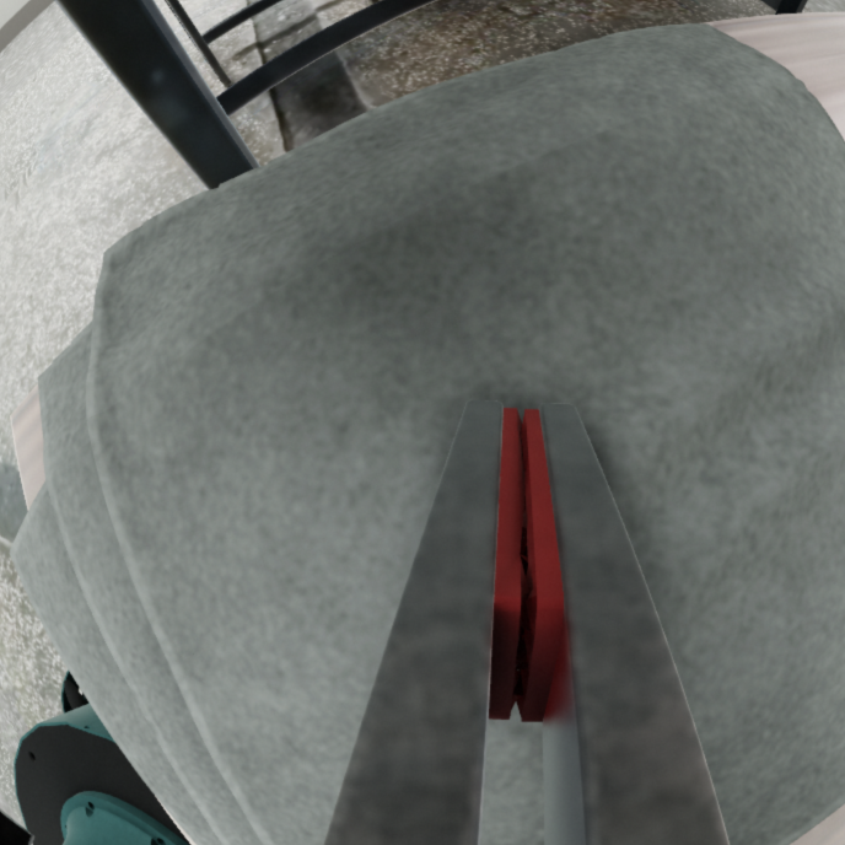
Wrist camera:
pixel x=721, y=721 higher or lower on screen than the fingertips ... lower
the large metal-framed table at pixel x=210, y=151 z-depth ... 9 inches
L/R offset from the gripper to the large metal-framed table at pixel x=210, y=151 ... left by 8 inches
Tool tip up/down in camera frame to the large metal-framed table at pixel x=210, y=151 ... up
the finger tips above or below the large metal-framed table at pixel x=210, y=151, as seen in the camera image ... below
